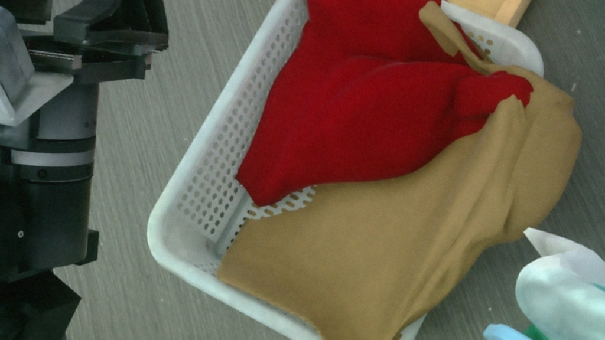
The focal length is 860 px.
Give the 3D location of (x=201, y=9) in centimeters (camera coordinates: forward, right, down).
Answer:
(99.4, -11.7, -18.6)

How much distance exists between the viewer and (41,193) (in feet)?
1.506

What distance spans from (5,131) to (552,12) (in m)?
0.659

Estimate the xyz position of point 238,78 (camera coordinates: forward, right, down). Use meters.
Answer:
(0.841, -0.063, -0.090)

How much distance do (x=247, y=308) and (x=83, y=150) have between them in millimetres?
337

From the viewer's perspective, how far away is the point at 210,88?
0.961 metres

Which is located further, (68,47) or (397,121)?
(397,121)

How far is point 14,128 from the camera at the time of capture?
1.460ft

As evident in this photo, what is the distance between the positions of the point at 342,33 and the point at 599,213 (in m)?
0.312

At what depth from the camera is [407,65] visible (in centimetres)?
82.3

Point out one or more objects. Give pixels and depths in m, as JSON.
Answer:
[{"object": "tan garment", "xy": [339, 269], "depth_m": 0.831}, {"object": "white basket", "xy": [169, 239], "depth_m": 0.817}, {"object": "red garment", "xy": [400, 100], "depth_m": 0.803}]

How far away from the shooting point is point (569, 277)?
1.520ft

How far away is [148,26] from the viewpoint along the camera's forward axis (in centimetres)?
48.5

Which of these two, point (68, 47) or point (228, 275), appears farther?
point (228, 275)

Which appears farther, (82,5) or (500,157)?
(500,157)

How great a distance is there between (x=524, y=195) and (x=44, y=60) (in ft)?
1.489

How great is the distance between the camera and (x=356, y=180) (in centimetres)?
84.2

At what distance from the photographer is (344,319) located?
30.81 inches
